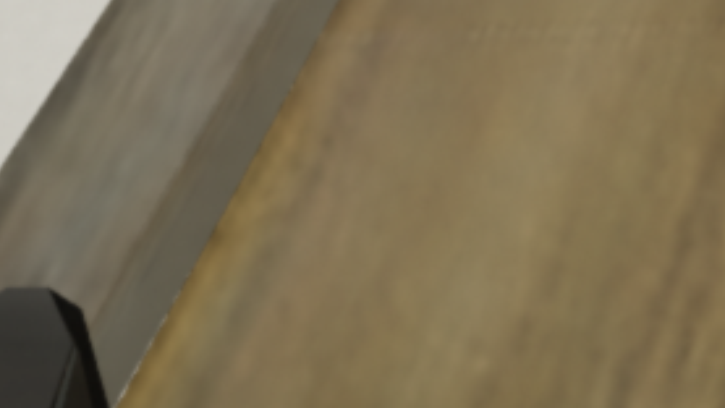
depth of the spot at pixel x=577, y=139

0.256 m.

is the camera less than 0.1 m away from the spot at pixel x=367, y=304
Answer yes or no.

No.

I'd like to know which is nearer the camera: the spot at pixel x=427, y=3 or the spot at pixel x=365, y=383.

The spot at pixel x=365, y=383.

